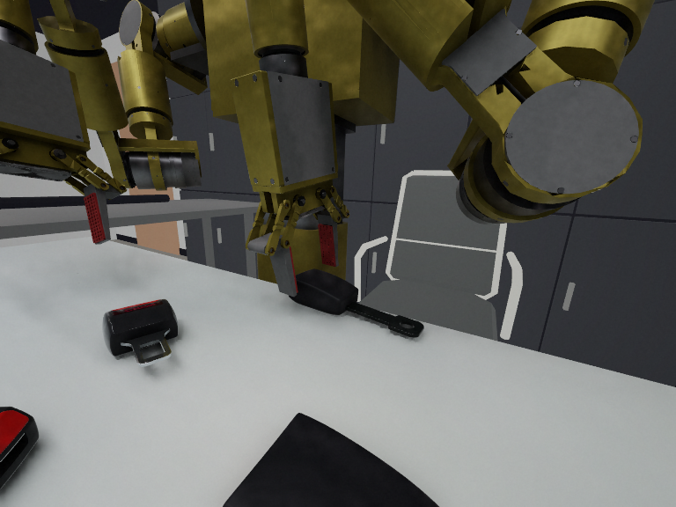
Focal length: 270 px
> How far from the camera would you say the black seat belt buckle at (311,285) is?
30.2 centimeters
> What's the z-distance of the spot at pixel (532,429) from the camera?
16.4 centimeters
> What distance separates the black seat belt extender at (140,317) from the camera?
22.7 centimeters
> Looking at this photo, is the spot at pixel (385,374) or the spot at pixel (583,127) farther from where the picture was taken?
The spot at pixel (385,374)
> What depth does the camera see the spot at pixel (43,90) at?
28.0 centimeters
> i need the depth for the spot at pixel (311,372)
20.7 centimeters
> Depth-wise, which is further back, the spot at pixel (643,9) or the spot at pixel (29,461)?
The spot at pixel (643,9)
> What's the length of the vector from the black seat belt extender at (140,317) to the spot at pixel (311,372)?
15.4 centimeters
